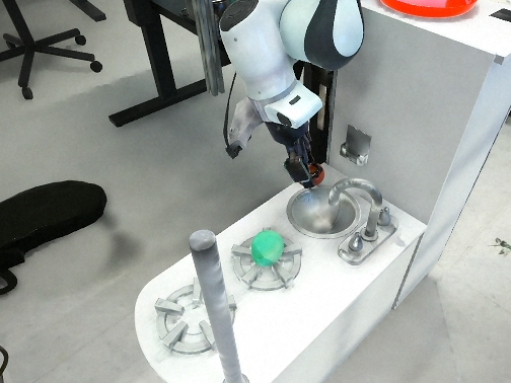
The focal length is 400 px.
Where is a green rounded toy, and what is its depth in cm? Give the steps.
Position in the image: (265, 241)
Opposite edges: (267, 230), (267, 266)
Size in the image = 266 − 230 = 36 px
True size ≈ 6.7 cm
Distance from the camera = focal length × true size / size in the image = 400 × 6.7 / 36 = 74.4 cm
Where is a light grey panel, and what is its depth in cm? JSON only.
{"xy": [336, 72], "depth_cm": 81.9}
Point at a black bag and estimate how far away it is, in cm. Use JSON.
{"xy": [56, 215], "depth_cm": 135.0}
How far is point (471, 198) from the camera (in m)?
1.572
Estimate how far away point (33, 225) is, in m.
1.310
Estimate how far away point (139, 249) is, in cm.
135.8
